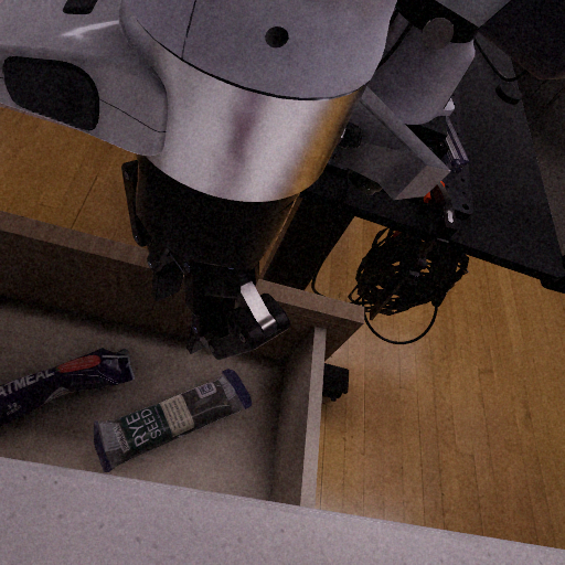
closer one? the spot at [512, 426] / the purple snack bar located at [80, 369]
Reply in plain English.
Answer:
The purple snack bar located at [80, 369] is in front.
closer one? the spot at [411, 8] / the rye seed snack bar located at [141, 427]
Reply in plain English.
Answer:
The rye seed snack bar located at [141, 427] is in front.
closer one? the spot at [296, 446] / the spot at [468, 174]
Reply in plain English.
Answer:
The spot at [296, 446] is in front.
